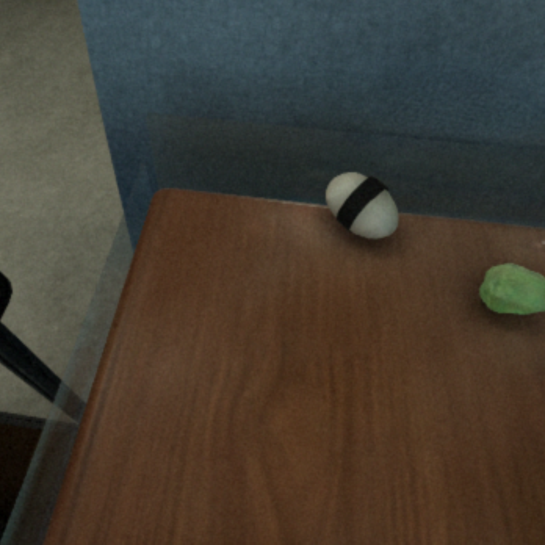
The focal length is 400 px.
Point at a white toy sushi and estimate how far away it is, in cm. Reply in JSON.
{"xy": [367, 212], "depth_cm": 26.2}
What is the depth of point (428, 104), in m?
0.31
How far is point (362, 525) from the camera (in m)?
0.19
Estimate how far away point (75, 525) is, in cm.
19.1
